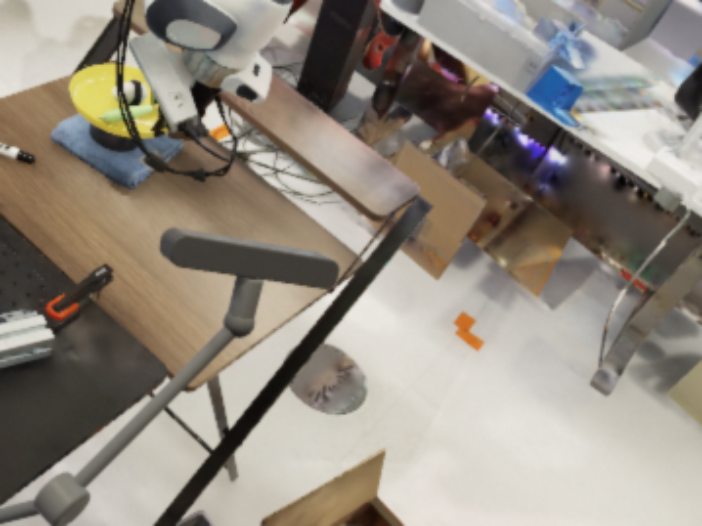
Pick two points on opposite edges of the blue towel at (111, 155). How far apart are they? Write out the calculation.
Physical size ≈ 17.0 cm
Edges: (58, 124), (148, 177)
Apparent size = √((148 - 58)² + (177 - 124)²) = 104 px
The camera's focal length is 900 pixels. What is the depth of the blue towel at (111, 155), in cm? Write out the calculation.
Depth = focal length · physical size / apparent size = 900 · 17.0 / 104 = 147.1 cm
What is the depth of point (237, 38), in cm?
114.1
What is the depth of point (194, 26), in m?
1.095
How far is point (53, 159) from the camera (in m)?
1.470
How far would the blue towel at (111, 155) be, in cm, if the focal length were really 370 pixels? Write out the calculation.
Depth = focal length · physical size / apparent size = 370 · 17.0 / 104 = 60.5 cm
